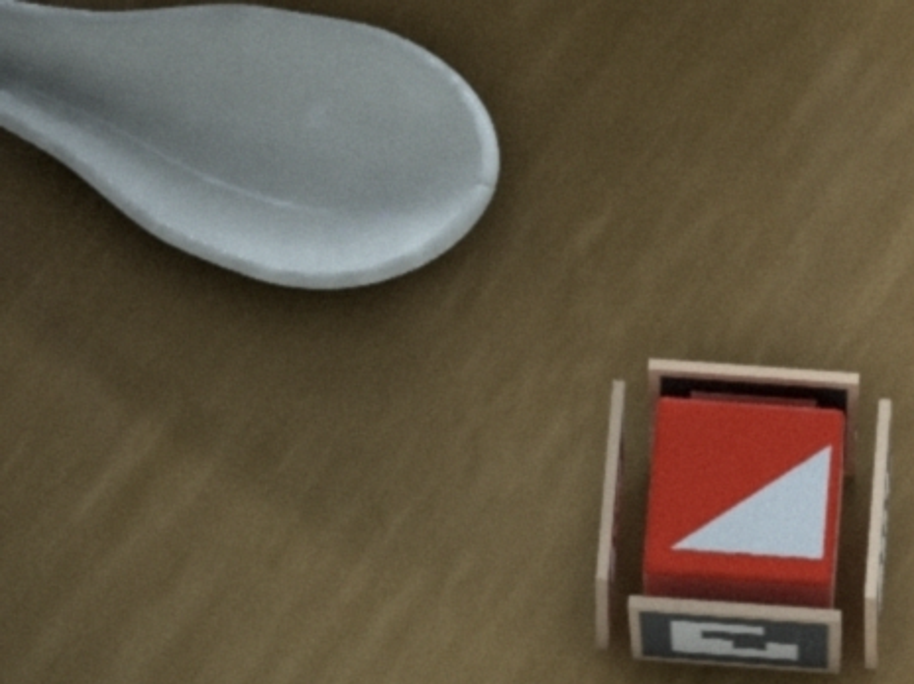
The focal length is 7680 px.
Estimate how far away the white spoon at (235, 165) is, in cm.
108.5
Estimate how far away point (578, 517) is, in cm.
104.7
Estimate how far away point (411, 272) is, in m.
1.06
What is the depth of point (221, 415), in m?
1.05
